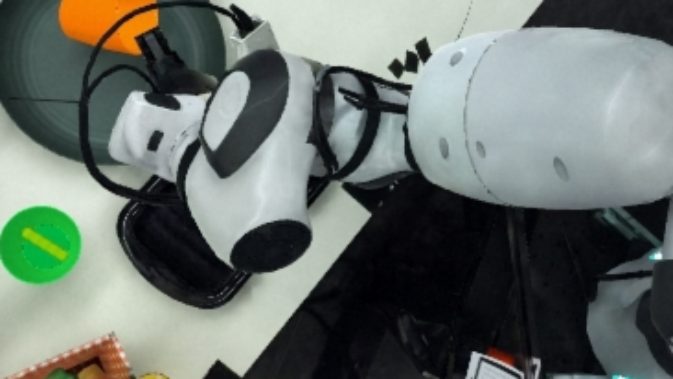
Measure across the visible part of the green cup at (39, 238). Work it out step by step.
Real span ≈ 8.0 cm
Endpoints: (39, 206), (39, 285)
Span in pixels = 285 - 206 = 79 px
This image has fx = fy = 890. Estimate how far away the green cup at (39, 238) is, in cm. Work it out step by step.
Depth = focal length · real span / span in pixels = 890 · 8.0 / 79 = 90.1 cm
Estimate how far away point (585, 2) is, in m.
2.082
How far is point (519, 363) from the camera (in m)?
1.044
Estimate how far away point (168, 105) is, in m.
0.784
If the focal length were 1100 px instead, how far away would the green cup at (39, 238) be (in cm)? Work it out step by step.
Depth = focal length · real span / span in pixels = 1100 · 8.0 / 79 = 111.4 cm
